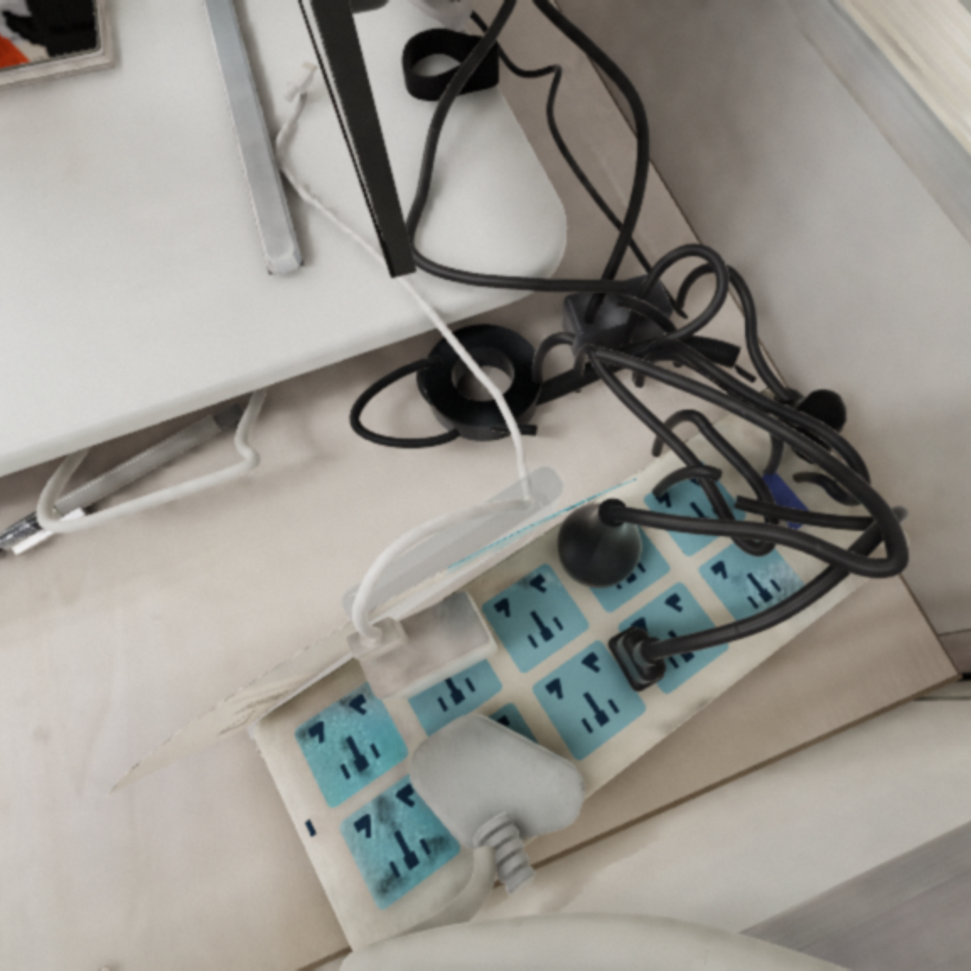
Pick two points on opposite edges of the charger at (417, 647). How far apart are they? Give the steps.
Actual size ≈ 4.5 cm
Endpoints: (364, 674), (481, 615)
Apparent size = sqrt((481 - 364)^2 + (674 - 615)^2) = 131 px
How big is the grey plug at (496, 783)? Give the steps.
Actual size ≈ 5.0 cm
Endpoints: (443, 728), (546, 834)
Apparent size = sqrt((546 - 443)^2 + (834 - 728)^2) = 148 px
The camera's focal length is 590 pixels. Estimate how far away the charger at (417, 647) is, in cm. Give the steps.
Distance from the camera = focal length * actual size / apparent size = 590 * 4.5 / 131 = 20.3 cm
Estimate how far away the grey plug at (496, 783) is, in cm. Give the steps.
Distance from the camera = focal length * actual size / apparent size = 590 * 5.0 / 148 = 19.9 cm
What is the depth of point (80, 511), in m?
0.29
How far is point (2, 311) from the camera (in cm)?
27.2
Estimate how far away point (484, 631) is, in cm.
20.8
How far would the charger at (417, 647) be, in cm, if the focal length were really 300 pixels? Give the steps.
Distance from the camera = focal length * actual size / apparent size = 300 * 4.5 / 131 = 10.3 cm
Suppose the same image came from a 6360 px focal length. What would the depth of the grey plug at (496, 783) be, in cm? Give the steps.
Distance from the camera = focal length * actual size / apparent size = 6360 * 5.0 / 148 = 214.9 cm
